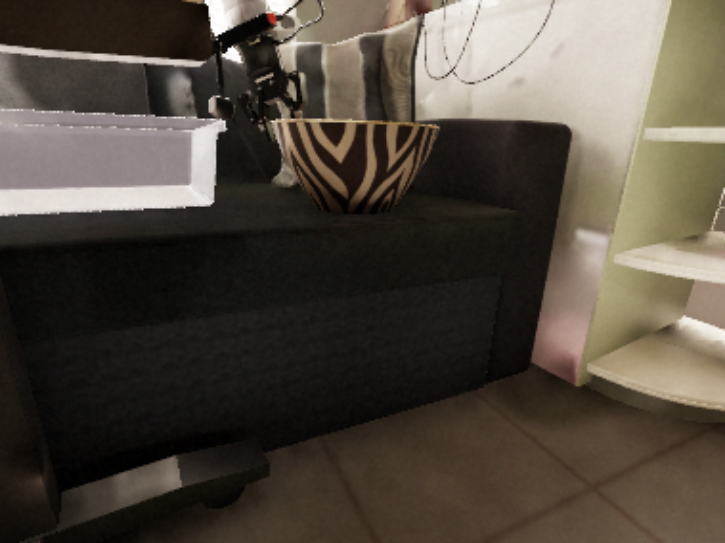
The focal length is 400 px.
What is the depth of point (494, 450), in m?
0.797
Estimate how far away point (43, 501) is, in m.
0.492
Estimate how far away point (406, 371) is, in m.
0.860
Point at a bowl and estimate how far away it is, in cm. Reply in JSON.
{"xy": [366, 182], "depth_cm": 67.6}
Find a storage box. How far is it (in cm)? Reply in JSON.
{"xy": [108, 161], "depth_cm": 64.9}
